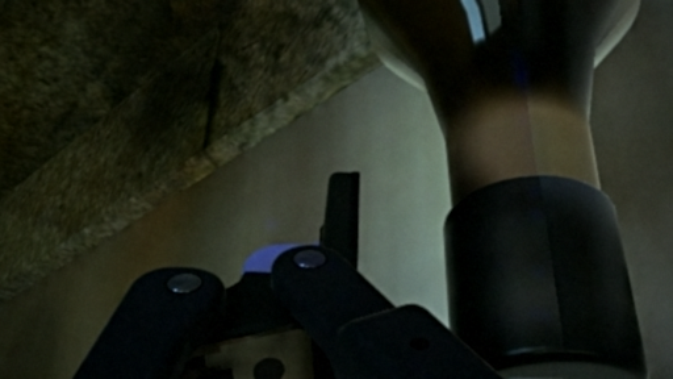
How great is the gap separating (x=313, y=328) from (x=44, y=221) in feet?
1.60

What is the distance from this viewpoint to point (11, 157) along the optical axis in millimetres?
600

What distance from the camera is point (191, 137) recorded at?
1.435ft

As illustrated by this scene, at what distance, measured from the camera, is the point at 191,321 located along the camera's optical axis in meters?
0.11

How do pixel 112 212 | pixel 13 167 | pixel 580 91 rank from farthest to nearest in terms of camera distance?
pixel 13 167
pixel 112 212
pixel 580 91

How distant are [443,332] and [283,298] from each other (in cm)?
2.9

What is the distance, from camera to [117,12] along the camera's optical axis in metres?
0.47

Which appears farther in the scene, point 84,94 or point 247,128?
point 84,94

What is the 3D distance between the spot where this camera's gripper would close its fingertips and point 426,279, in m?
0.12

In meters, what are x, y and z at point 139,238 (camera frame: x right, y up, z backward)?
(-0.117, -0.029, -0.464)

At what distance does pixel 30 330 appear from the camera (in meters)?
0.53

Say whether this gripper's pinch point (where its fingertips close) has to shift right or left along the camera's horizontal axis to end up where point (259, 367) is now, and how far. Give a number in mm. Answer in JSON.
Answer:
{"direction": "left", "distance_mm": 50}

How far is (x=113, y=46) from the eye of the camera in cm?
49.6

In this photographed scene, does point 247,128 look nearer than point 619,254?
No

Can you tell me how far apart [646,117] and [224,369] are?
0.18 metres

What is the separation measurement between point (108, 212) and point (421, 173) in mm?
242

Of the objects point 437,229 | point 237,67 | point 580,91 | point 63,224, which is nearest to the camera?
point 580,91

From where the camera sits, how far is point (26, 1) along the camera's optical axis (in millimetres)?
466

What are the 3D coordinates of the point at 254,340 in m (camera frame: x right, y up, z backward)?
(-0.012, -0.022, -0.114)

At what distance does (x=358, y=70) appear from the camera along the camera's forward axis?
36.2cm

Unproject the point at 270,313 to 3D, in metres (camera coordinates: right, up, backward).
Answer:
(-0.010, -0.019, -0.118)

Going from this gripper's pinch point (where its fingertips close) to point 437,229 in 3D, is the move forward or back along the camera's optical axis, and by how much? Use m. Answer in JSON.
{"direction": "forward", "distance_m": 0.119}

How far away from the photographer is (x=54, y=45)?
1.628ft

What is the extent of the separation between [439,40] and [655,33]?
5.13 inches

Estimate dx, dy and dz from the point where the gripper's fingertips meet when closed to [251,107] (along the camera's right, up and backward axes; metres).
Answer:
(-0.082, 0.044, -0.230)

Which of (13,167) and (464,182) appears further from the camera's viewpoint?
(13,167)

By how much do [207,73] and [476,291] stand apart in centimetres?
35.6
